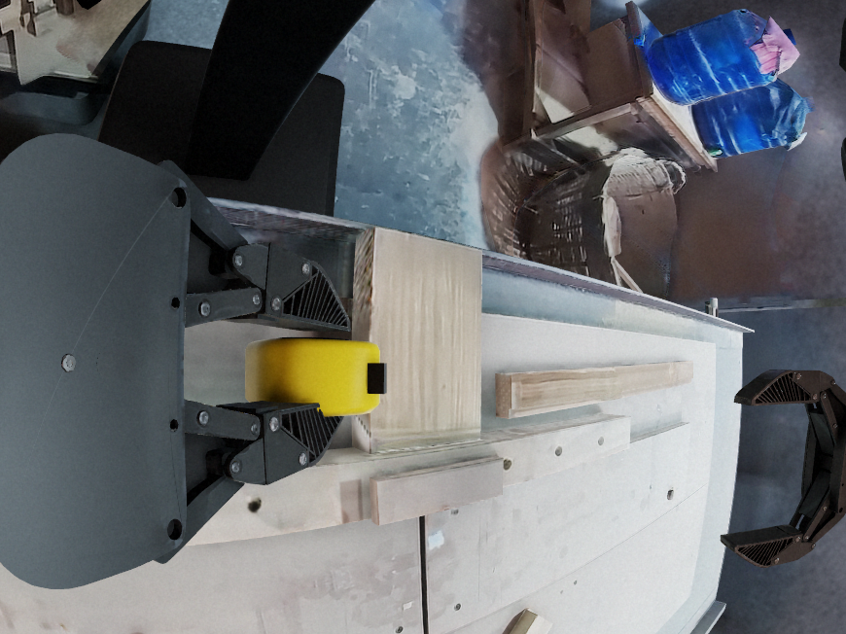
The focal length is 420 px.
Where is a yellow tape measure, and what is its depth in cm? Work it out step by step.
Location: (317, 377)
Edge pixels: (316, 337), (316, 402)
Size in the image = 402 - 337 = 65 px
Actual size ≈ 2.6 cm
Depth = focal length * actual size / size in the image = 420 * 2.6 / 65 = 16.8 cm
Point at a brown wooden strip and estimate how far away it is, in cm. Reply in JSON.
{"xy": [558, 396], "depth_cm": 37.8}
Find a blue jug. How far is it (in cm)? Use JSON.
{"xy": [739, 48], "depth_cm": 83.7}
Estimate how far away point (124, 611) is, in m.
0.144
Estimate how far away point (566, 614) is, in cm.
42.5
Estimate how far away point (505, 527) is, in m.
0.334
